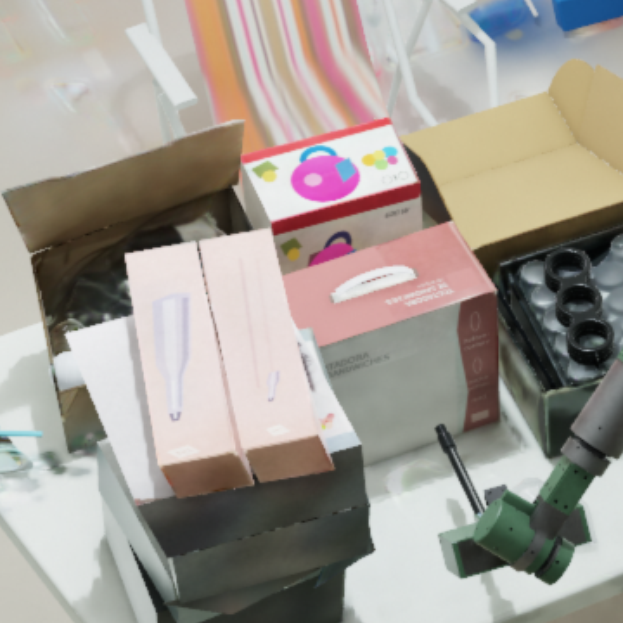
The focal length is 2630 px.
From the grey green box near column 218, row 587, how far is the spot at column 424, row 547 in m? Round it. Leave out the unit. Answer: 0.4
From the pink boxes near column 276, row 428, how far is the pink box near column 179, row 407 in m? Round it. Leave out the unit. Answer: 0.1
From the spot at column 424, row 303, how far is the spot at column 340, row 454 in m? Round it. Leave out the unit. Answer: 0.4
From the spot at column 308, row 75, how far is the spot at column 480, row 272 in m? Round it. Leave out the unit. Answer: 1.3
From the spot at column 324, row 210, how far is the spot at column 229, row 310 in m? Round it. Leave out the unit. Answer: 0.5
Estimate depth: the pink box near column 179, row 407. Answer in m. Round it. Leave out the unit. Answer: 2.8
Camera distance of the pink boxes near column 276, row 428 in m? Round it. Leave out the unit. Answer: 2.8
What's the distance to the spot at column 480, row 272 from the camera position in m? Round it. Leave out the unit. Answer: 3.2
